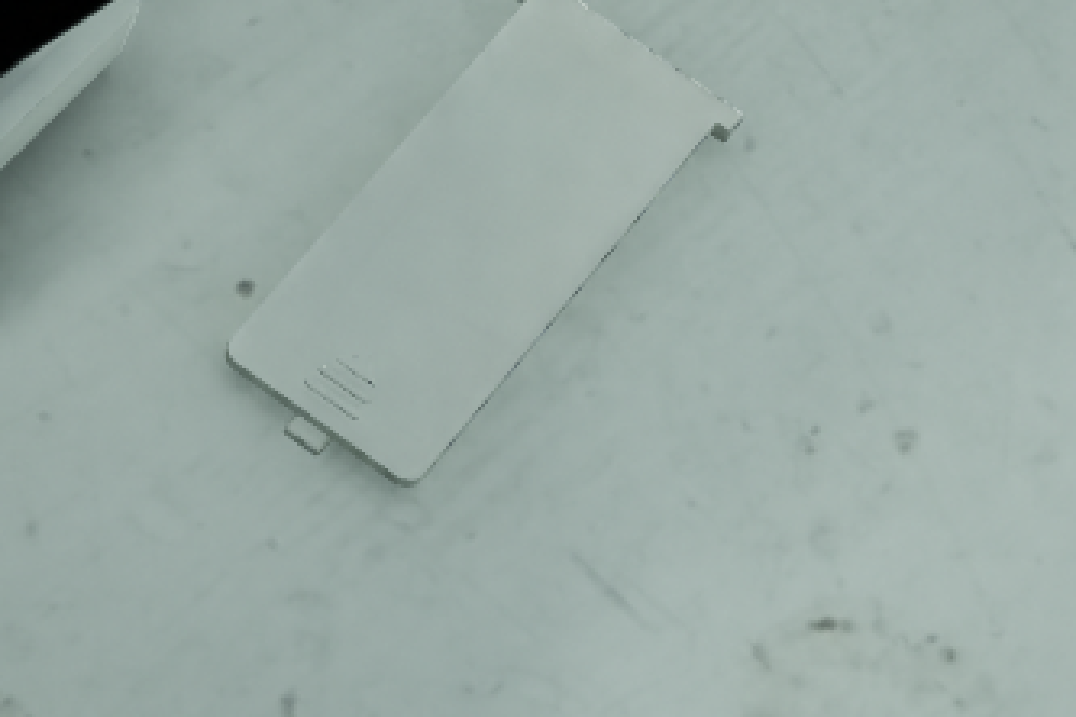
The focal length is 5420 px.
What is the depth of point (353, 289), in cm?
54.7
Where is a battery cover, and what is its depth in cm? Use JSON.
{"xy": [473, 295], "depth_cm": 54.9}
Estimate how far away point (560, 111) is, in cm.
56.3
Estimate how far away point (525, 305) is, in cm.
54.9
